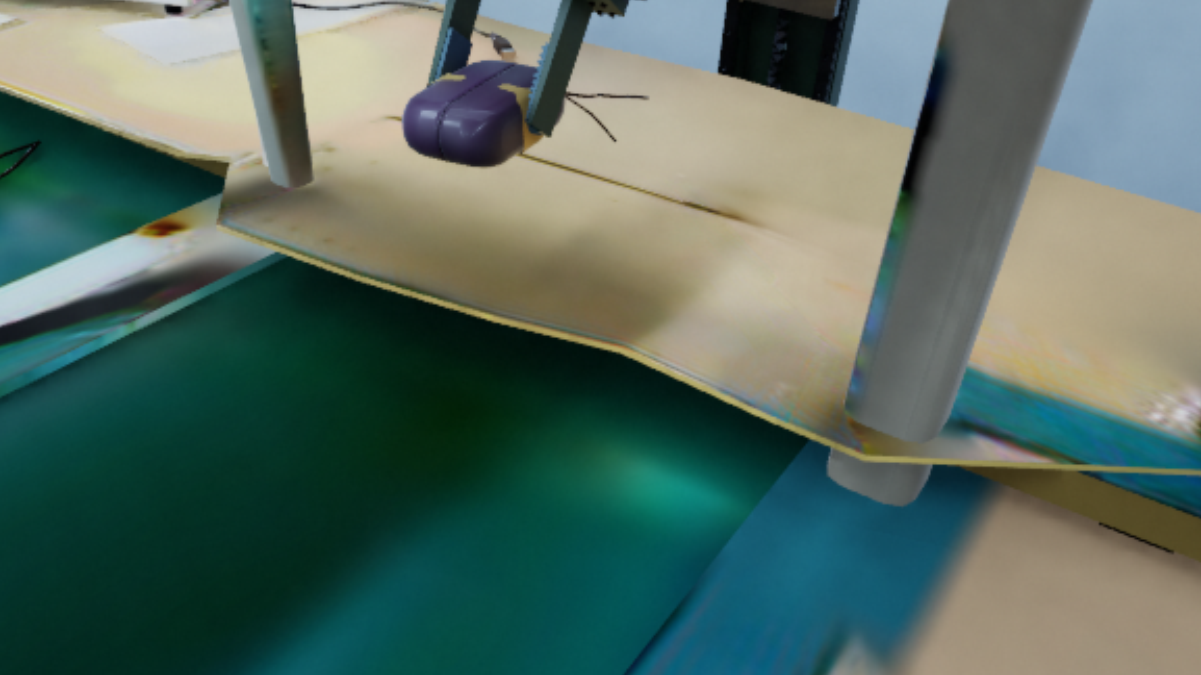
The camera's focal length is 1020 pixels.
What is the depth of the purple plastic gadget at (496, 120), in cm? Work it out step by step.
Actual size ≈ 5.8 cm
Edge pixels: (441, 151), (528, 103)
Size in pixels = √((528 - 441)² + (151 - 103)²) = 99 px
Distance = focal length × actual size / size in pixels = 1020 × 5.8 / 99 = 59.8 cm
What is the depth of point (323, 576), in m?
0.510
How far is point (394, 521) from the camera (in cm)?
54.4
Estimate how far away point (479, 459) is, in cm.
59.0
